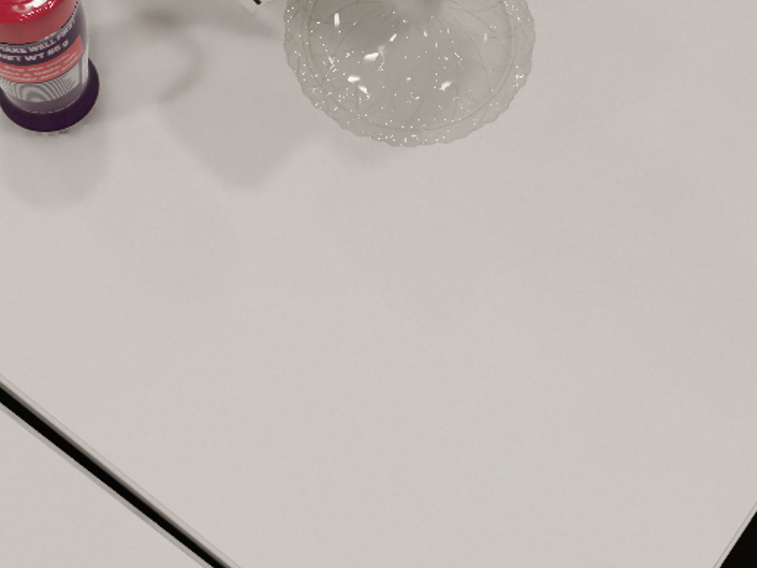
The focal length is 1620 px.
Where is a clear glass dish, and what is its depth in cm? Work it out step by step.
Pixel: (377, 56)
Edge pixels: (284, 34), (535, 34)
Apparent span = 535 - 284 = 251 px
Real span ~ 12.9 cm
Depth = focal length * real span / apparent span = 1620 * 12.9 / 251 = 83.3 cm
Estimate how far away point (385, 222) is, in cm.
79.4
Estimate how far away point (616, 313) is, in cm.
79.2
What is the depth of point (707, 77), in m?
0.855
